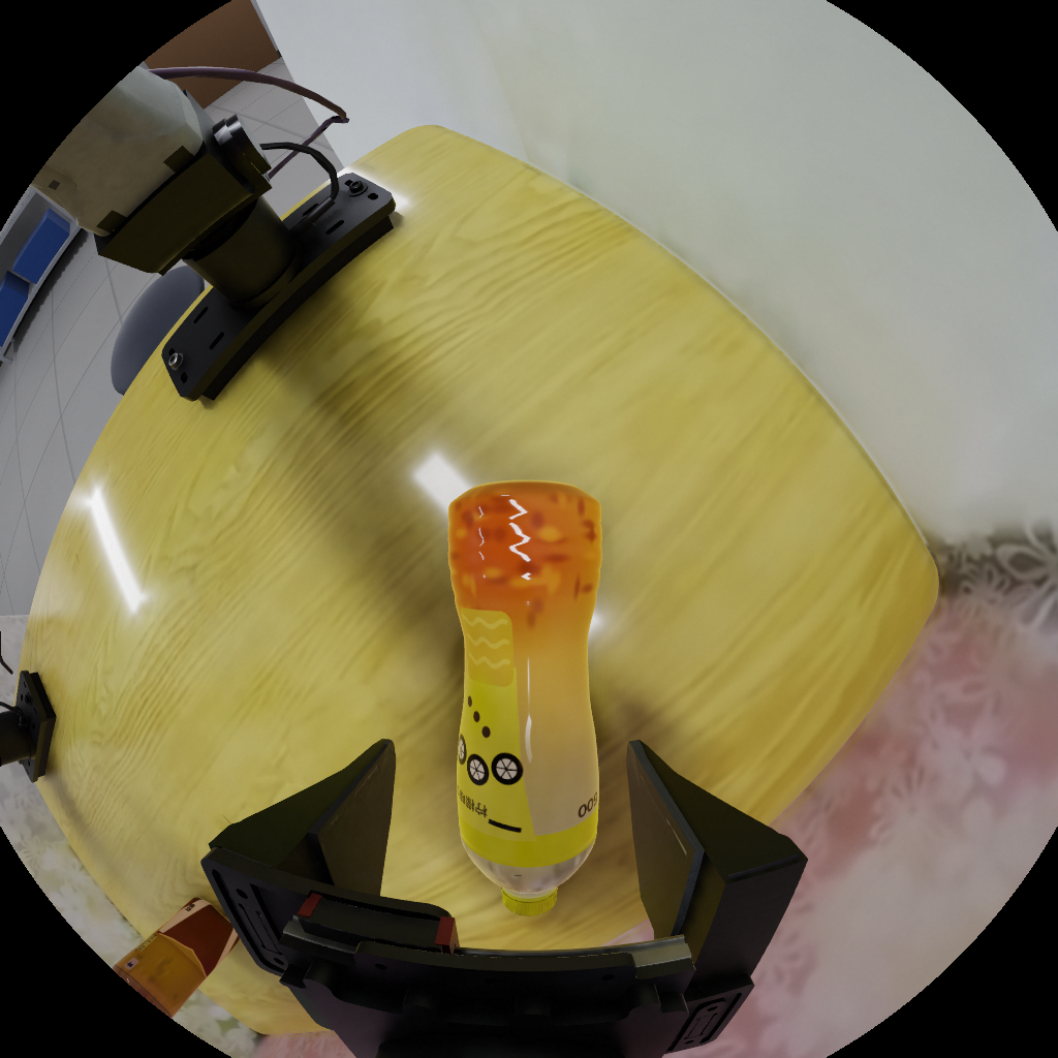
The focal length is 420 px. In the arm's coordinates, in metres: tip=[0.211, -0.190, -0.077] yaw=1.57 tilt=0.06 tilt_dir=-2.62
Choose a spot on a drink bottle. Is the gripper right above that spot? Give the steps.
Drink bottle: at (514, 704)
Spot straight below the gripper: (513, 764)
Offset right in the image ≈ 0.000 m
Offset up in the image ≈ 0.025 m
Image right, in the arm's axes = (cos(yaw), sin(yaw)) = (cos(1.57), sin(1.57)) = (0.001, 1.000)
Image up, in the arm's axes = (-sin(yaw), cos(yaw)) = (-1.000, 0.001)
Move = offset right * image right + offset up * image up = 0.000 * (0.001, 1.000) + 0.025 * (-1.000, 0.001) = (-0.025, 0.000) m
Goal = tip + move = (0.211, -0.190) + (-0.025, 0.000) = (0.186, -0.190) m
Length of the move = sqrt((-0.025)^2 + 0.000^2) = 0.025 m
Lined up (within 0.02 m)? 0.025 >= 0.02, so no
